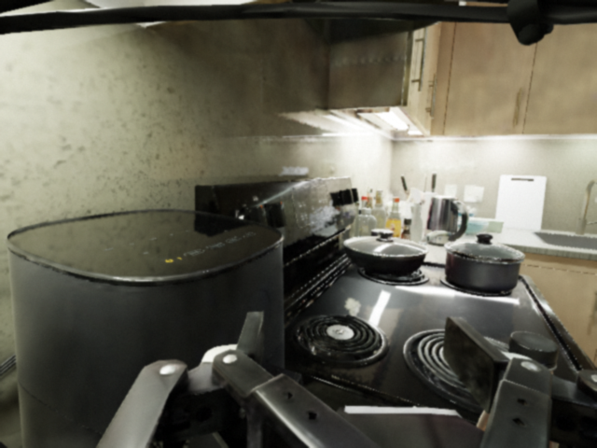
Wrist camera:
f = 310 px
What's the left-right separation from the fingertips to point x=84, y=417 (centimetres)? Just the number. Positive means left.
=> 20.7
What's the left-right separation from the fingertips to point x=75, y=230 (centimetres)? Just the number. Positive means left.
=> 27.8
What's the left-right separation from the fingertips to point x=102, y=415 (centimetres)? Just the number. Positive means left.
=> 18.7
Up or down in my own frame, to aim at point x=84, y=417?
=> down
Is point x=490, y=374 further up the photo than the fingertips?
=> no
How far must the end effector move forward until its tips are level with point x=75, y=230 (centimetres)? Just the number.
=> 20.1
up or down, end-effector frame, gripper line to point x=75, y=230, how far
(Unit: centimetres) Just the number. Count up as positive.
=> 1.2
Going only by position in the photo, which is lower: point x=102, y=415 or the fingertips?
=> point x=102, y=415
